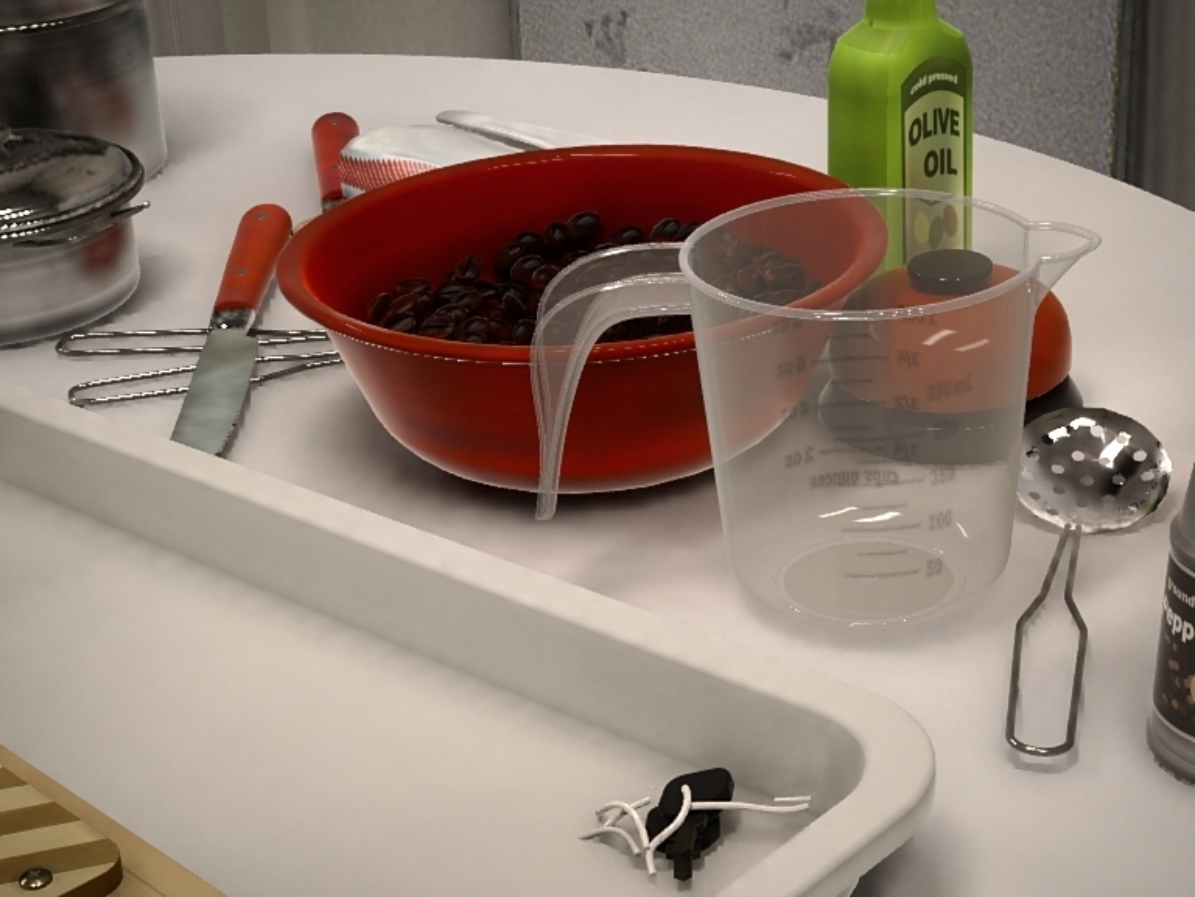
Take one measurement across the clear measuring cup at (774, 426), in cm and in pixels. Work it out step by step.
Real size ≈ 9.7 cm
Edges: (732, 571), (844, 188)
Size in pixels = √((844 − 732)² + (571 − 188)²) = 399 px
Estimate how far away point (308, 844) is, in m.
0.511
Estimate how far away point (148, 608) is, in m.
0.610
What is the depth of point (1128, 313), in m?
0.754
